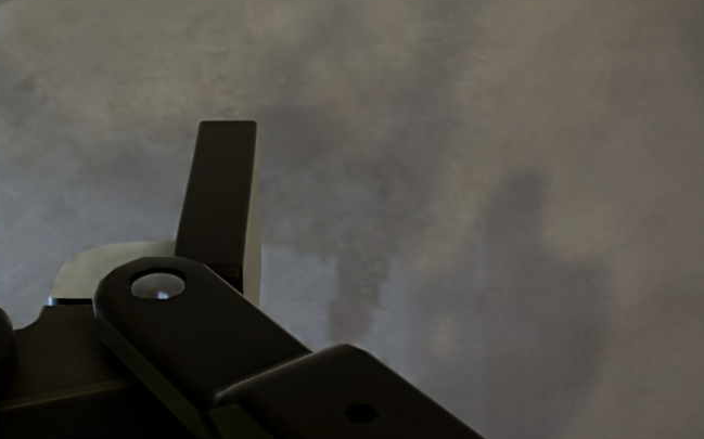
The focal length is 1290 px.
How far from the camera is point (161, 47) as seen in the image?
0.264 meters

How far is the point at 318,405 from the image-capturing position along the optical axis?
0.091m

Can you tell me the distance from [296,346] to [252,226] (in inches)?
1.40

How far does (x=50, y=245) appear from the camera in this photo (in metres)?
0.285

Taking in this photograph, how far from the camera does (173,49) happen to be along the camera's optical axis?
0.264 metres

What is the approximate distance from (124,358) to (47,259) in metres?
0.185

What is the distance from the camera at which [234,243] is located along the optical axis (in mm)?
125

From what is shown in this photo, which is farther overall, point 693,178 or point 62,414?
point 693,178

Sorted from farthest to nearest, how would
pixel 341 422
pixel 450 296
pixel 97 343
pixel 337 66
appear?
pixel 450 296 > pixel 337 66 > pixel 97 343 > pixel 341 422

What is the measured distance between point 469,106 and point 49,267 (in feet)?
0.330

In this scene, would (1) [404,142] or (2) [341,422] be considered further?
(1) [404,142]

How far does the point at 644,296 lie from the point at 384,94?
7.6 cm

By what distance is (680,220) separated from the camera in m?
0.282

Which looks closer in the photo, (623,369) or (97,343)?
(97,343)

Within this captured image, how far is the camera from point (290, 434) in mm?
88

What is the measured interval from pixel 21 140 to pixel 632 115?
0.426 ft

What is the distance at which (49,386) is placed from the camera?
10.8 centimetres

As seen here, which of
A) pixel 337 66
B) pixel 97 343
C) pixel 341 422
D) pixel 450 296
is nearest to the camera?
pixel 341 422

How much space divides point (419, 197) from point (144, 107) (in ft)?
0.204

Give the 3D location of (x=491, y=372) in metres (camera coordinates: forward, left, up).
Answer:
(0.300, -0.032, -0.035)

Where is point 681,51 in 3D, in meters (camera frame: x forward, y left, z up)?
(0.264, -0.067, 0.034)

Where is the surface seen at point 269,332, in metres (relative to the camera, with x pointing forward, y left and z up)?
(0.106, 0.007, -0.009)

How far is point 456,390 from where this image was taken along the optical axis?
0.302 m
